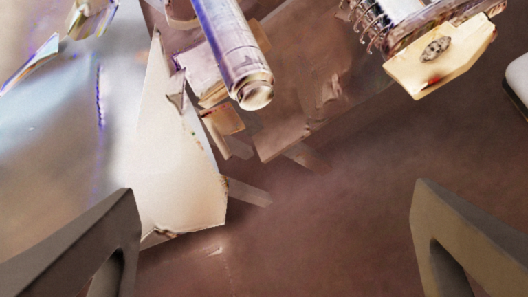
Operator: find the forward offset of the tan block at [405, 71] from the fingertips along the gripper's axis
Robot: Approx. 10.0 in.
Operator: Which way to the long cylinder at [238, 48] from the tool tip, left or right?
Robot: Confirmed: left.
Operator: How far laterally do the gripper fingers have to travel to be aligned with pixel [401, 1]?
Robot: For pixel [401, 1]: 4.5 in to the right.
Operator: from the fingertips, is pixel [246, 50] under 30 in away
Answer yes or no.
Robot: yes
